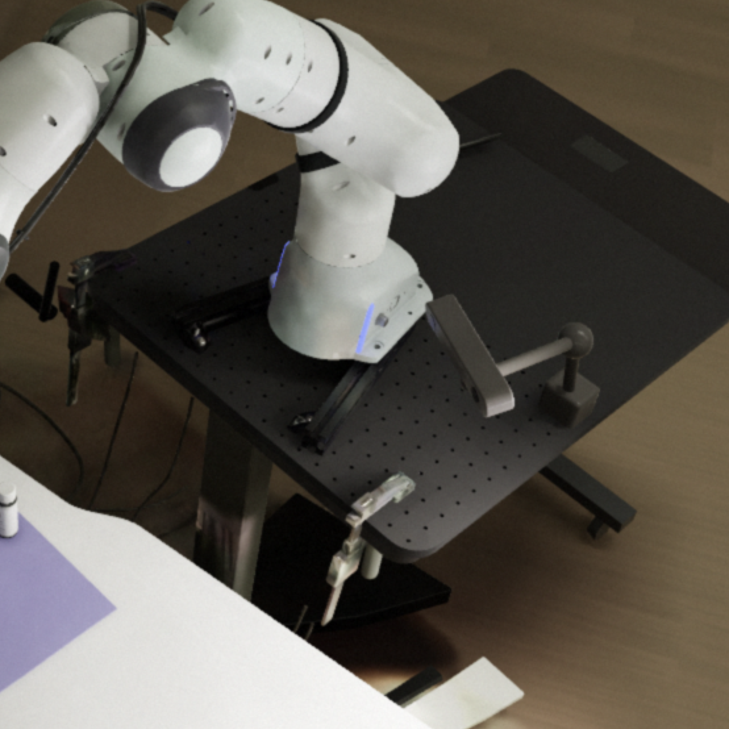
The spot at pixel (20, 87) vs the spot at pixel (424, 550), which is nearer the lens? Answer: the spot at pixel (20, 87)
Depth order question: does the spot at pixel (46, 91) come after the spot at pixel (417, 502) going away from the camera? Reply YES or NO. Answer: NO
depth of the spot at pixel (269, 57) Answer: roughly 1.49 m
Under 3 m from the camera, the spot at pixel (424, 100)? Reply YES or NO. Answer: YES
How far back from the lens is the spot at pixel (288, 236)? Answer: roughly 2.13 m
Distance between the spot at pixel (424, 550) and the spot at pixel (288, 236) please Answer: roughly 0.55 m
